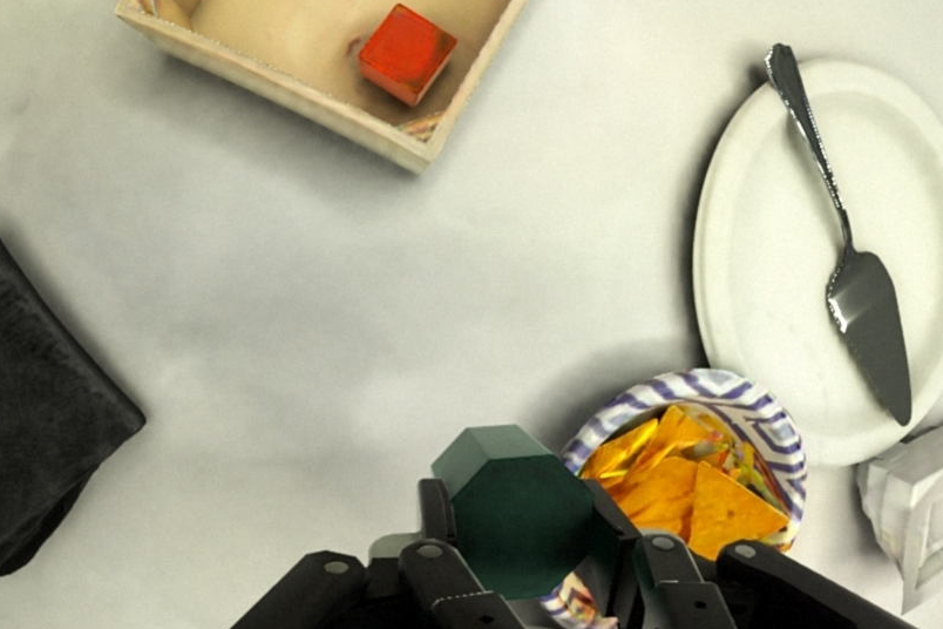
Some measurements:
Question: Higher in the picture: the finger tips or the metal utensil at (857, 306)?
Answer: The metal utensil at (857, 306) is higher in the picture.

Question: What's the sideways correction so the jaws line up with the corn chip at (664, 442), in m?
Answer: It comes to 0.101 m to the right.

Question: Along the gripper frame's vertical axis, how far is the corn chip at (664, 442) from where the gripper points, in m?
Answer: The up/down offset of the corn chip at (664, 442) from the tool axis, in the gripper's own frame, is 0.022 m down.

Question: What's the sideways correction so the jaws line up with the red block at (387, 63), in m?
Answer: It comes to 0.030 m to the left.

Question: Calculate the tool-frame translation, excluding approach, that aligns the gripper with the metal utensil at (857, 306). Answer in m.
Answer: Go 0.222 m to the right and 0.048 m up.

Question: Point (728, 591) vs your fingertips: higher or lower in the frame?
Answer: Point (728, 591) is lower in the frame.

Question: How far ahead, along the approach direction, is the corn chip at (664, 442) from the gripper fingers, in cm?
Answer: The corn chip at (664, 442): 10.5 cm.

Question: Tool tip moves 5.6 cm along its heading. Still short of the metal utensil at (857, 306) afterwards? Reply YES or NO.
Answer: YES.

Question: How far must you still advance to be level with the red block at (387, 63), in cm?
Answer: About 9.0 cm.

